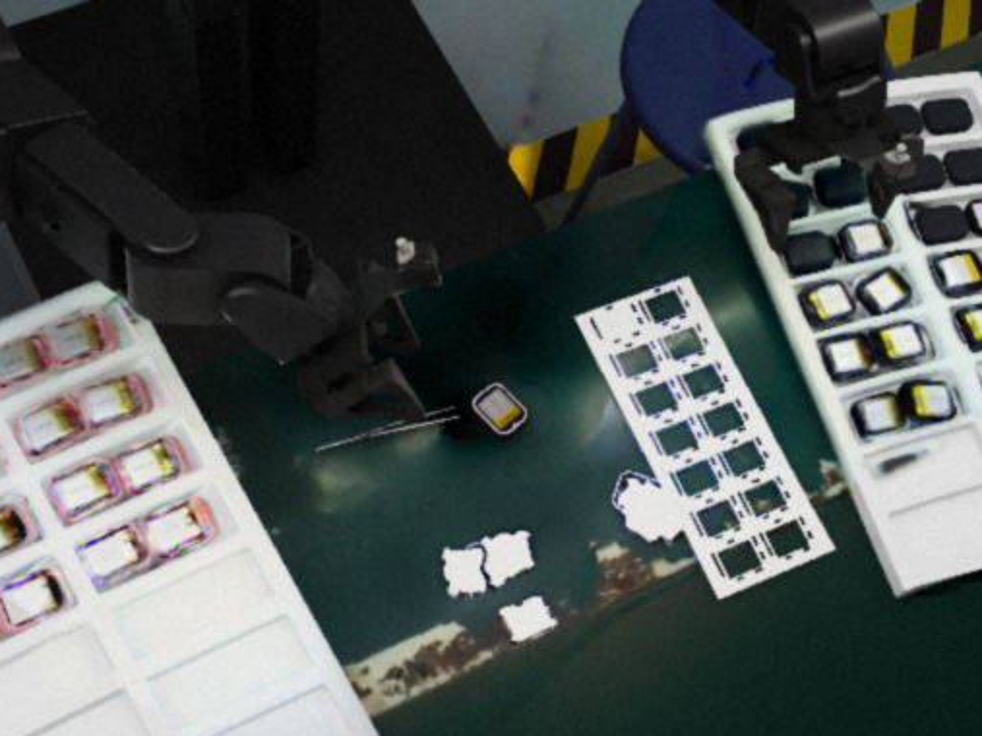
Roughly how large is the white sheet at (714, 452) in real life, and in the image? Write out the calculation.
Actual size: about 27.8 cm
Edges: (634, 296), (776, 573)
Size in pixels = sqrt((776 - 634)^2 + (573 - 296)^2) = 311 px
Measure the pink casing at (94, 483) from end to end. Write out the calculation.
Actual size: about 5.4 cm
Edges: (52, 503), (119, 473)
Size in pixels = sqrt((119 - 52)^2 + (503 - 473)^2) = 73 px
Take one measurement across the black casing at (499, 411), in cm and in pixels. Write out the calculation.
Actual size: about 5.0 cm
Edges: (479, 391), (519, 431)
Size in pixels = sqrt((519 - 479)^2 + (431 - 391)^2) = 57 px
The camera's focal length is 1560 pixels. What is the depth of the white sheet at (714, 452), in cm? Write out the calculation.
Distance = focal length * actual size / size in pixels = 1560 * 27.8 / 311 = 139.4 cm
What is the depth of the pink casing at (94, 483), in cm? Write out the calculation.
Distance = focal length * actual size / size in pixels = 1560 * 5.4 / 73 = 115.4 cm
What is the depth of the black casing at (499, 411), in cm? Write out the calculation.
Distance = focal length * actual size / size in pixels = 1560 * 5.0 / 57 = 136.8 cm
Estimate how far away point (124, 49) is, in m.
2.013
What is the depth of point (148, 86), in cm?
199.5
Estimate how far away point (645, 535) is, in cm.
131.1
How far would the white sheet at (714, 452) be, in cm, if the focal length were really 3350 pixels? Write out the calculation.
Distance = focal length * actual size / size in pixels = 3350 * 27.8 / 311 = 299.5 cm
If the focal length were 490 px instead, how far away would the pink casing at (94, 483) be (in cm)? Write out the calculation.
Distance = focal length * actual size / size in pixels = 490 * 5.4 / 73 = 36.2 cm
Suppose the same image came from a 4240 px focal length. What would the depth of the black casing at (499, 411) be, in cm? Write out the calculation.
Distance = focal length * actual size / size in pixels = 4240 * 5.0 / 57 = 371.9 cm
